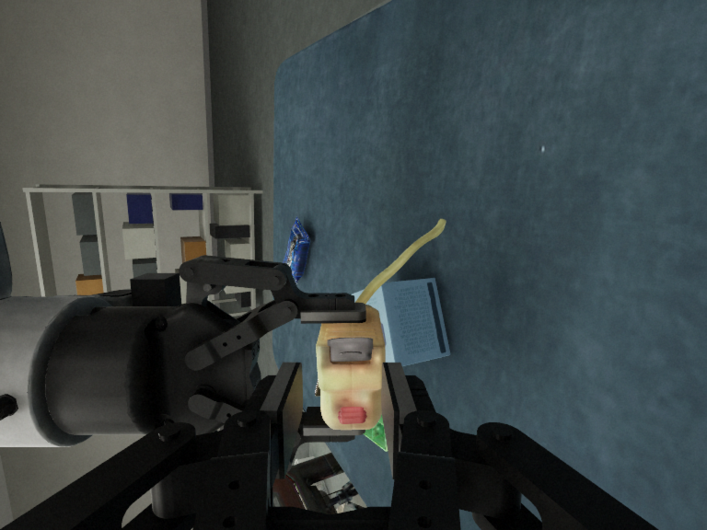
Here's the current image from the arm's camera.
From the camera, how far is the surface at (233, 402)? Roughly 23.2cm.
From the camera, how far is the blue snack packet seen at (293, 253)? Roughly 75.5cm.
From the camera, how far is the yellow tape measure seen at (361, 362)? Roughly 19.5cm.
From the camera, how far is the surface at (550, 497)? Roughly 8.0cm.
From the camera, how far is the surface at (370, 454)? Roughly 60.5cm.
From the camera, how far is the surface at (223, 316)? Roughly 24.2cm.
